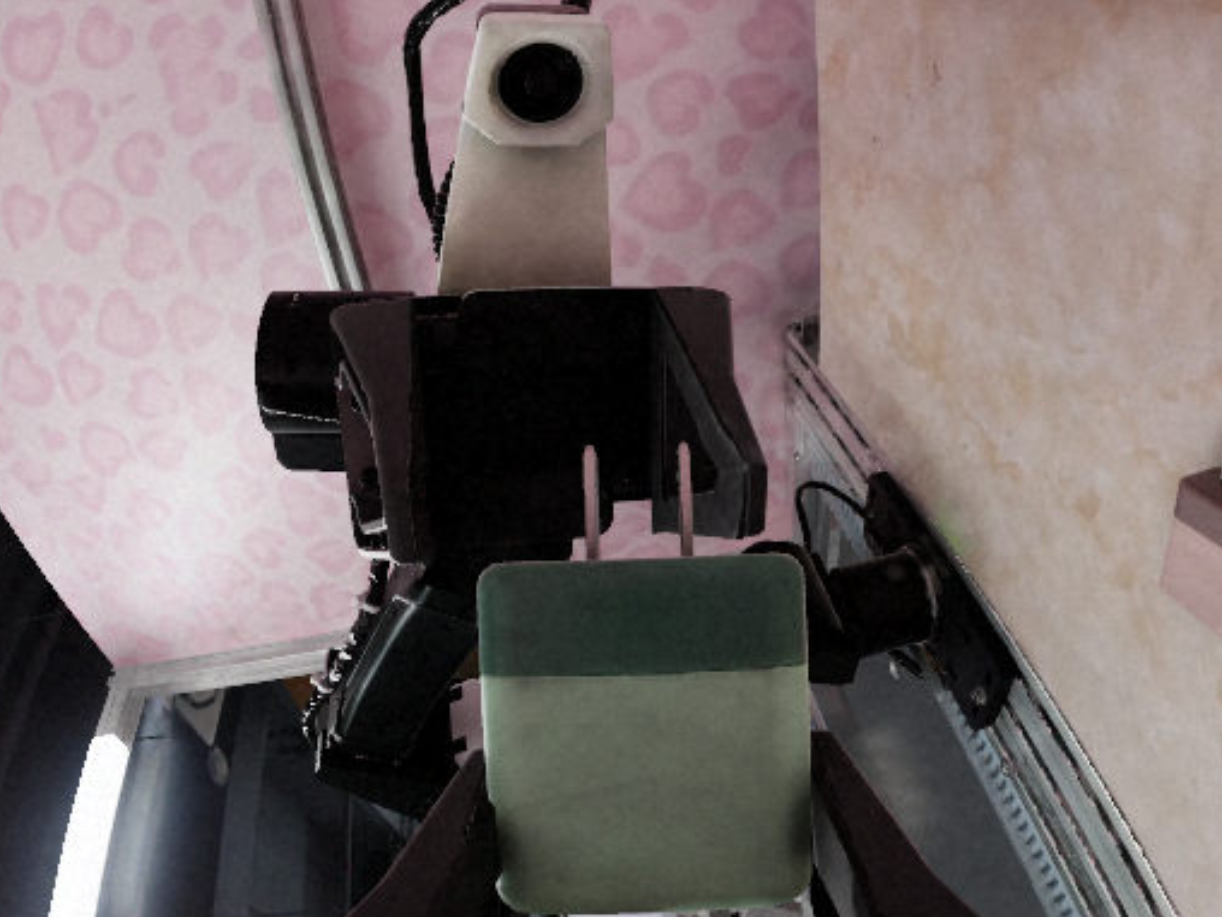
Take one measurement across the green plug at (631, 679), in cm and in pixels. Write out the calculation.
Physical size ≈ 3.9 cm
Edges: (481, 685), (808, 672)
Apparent size = sqrt((808 - 481)^2 + (685 - 672)^2) = 327 px
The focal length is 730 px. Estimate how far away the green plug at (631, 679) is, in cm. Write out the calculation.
Distance from the camera = focal length * physical size / apparent size = 730 * 3.9 / 327 = 8.7 cm
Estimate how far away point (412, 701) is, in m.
0.393
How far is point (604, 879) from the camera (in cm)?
8.0
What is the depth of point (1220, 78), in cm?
16.0
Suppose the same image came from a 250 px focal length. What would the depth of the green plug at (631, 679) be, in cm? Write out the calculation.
Distance from the camera = focal length * physical size / apparent size = 250 * 3.9 / 327 = 3.0 cm
